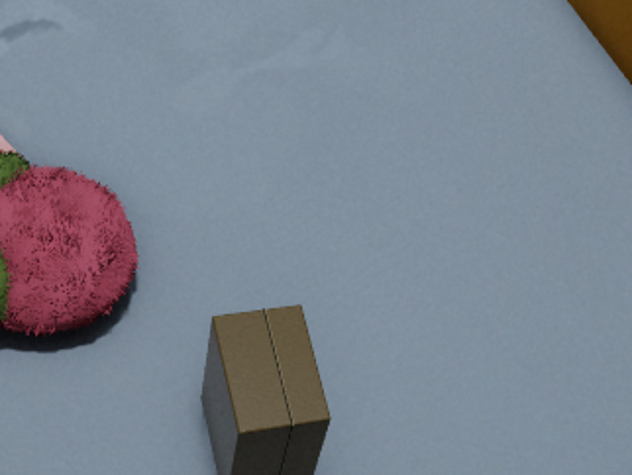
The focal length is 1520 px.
Of the surface at (254, 313) and the surface at (621, 50), the one in front from the camera's view is the surface at (254, 313).
The distance between the lens and the small brown box at (246, 356) is 64 cm.
In camera coordinates, the surface at (279, 422) has a depth of 62 cm.
